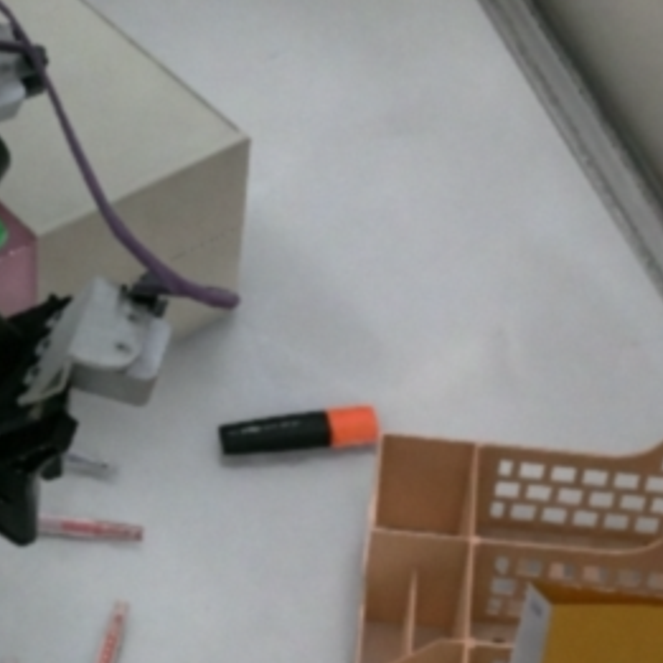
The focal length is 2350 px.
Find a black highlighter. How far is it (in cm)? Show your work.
Position in the image: (234, 438)
Edges: (218, 440), (330, 428)
Apparent size = sqrt((330 - 218)^2 + (440 - 428)^2) = 113 px
Actual size ≈ 7.5 cm
Distance from the camera = focal length * actual size / apparent size = 2350 * 7.5 / 113 = 156.0 cm
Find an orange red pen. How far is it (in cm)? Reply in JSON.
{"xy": [105, 659], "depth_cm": 143.3}
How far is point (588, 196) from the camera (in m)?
1.84
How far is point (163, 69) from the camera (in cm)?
160.7
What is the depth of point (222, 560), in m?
1.52
